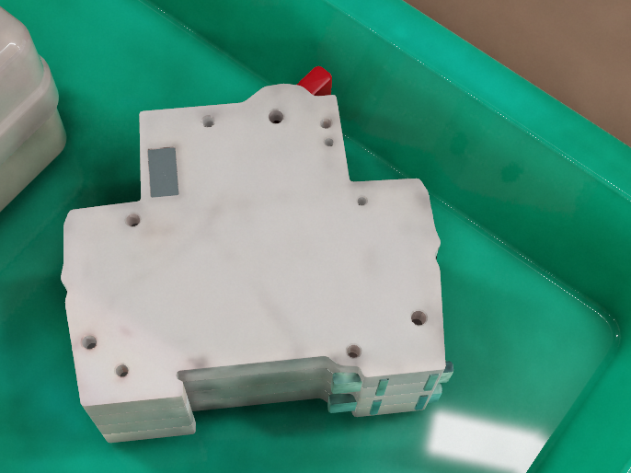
In the depth comparison of point x=431, y=444 and point x=540, y=84, the closer one is point x=431, y=444.
Looking at point x=330, y=12 and the white circuit breaker at x=308, y=297, the camera sits closer to the white circuit breaker at x=308, y=297.
From the lens, point x=334, y=324 is about 22 centimetres away.
The depth of point x=545, y=66 is 29 centimetres.
The estimated depth of point x=354, y=219 from the camera is 23 centimetres.
From the viewpoint of this photo, point x=133, y=359 is 22 centimetres away.
The actual distance between point x=330, y=12 and point x=431, y=444 is close to 10 centimetres.
